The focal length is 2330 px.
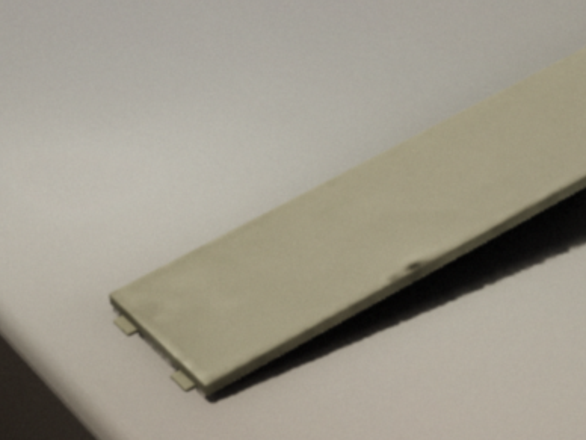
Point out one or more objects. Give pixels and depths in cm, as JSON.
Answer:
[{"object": "battery cover", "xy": [376, 204], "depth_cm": 39.7}]

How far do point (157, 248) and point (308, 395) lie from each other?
0.151ft

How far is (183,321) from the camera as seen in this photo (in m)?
0.38

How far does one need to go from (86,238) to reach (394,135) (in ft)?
0.20

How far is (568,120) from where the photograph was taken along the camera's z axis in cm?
41.0

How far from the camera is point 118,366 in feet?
1.23

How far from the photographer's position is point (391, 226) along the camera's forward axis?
39.2 cm

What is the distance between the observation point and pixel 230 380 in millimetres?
369

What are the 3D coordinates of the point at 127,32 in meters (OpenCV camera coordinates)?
(-0.032, -0.036, 0.454)

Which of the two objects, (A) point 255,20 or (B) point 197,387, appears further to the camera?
(A) point 255,20

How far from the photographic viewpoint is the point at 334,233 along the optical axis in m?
0.39

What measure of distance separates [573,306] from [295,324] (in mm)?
48

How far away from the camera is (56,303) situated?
0.39m

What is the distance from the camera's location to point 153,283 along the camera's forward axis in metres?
0.39

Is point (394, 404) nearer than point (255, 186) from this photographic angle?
Yes

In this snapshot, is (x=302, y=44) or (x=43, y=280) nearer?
(x=43, y=280)

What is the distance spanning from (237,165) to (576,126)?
61mm

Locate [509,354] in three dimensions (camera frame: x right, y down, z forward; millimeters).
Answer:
(35, 22, 377)
